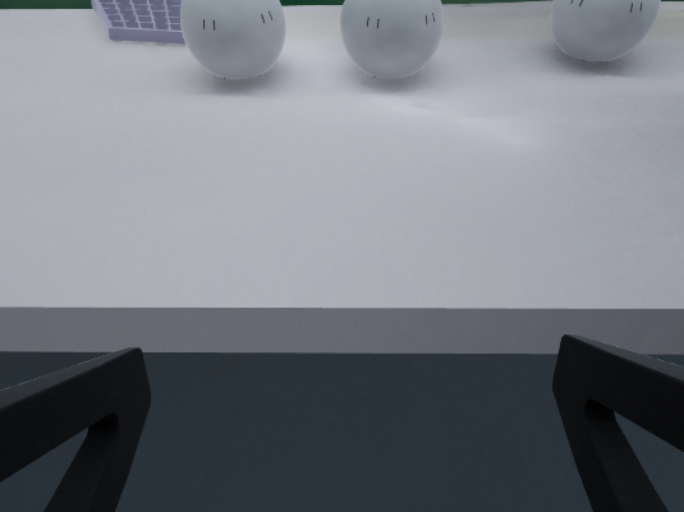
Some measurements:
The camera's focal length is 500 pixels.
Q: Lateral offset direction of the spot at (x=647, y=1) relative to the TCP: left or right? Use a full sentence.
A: The side of the gripper that the spot at (x=647, y=1) is on is the right.
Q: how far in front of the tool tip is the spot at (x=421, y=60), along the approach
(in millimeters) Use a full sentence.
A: Along the gripper's pointing direction, the spot at (x=421, y=60) lies ahead of the fingertips by 245 millimeters.
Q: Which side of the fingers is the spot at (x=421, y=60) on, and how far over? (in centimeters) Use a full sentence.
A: Taken left-right from the claw, the spot at (x=421, y=60) is located 4.2 centimeters right.
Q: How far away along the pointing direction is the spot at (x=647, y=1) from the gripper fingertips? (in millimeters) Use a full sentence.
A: The gripper's remaining advance to be level with the spot at (x=647, y=1) is 254 millimeters.
